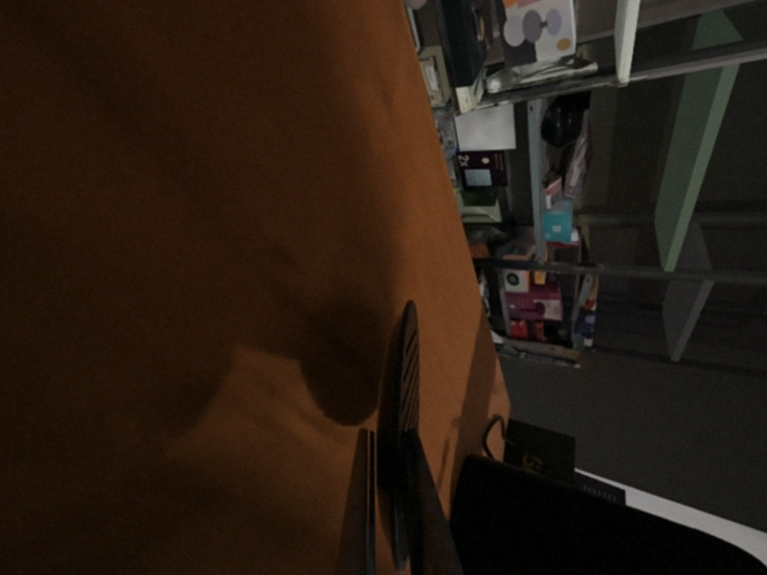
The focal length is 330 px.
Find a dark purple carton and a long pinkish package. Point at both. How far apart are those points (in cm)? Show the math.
Dark purple carton: at (490, 172), depth ≈ 148.6 cm
Long pinkish package: at (581, 154), depth ≈ 129.4 cm
Gap across the image ≈ 28.2 cm
Depth gap = 148.6 - 129.4 = 19.2 cm
Straight-line distance = √(gap across the image² + depth gap²) = √(28.2² + 19.2²) = 34.1 cm
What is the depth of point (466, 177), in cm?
155.1
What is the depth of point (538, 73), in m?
1.083
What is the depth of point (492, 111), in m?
1.283
